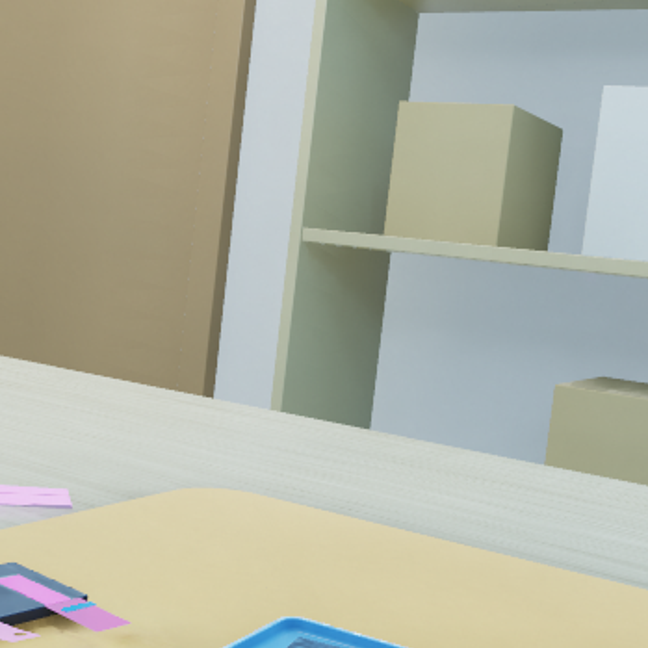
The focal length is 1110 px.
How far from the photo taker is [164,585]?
46.4cm

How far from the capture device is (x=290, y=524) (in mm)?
593

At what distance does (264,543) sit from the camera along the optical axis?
1.805 feet

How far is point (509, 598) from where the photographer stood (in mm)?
508

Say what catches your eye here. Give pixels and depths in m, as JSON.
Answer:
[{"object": "pink adhesive sheet", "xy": [6, 498], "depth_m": 0.572}]

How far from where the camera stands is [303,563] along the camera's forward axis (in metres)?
0.523

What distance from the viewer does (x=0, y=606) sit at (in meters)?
0.395

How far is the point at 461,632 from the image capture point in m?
0.453

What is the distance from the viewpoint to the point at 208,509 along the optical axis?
604mm

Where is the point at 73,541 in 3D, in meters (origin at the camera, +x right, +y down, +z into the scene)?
(-0.117, 0.101, 0.512)

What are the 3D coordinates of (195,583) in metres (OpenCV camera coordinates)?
(-0.055, 0.111, 0.471)
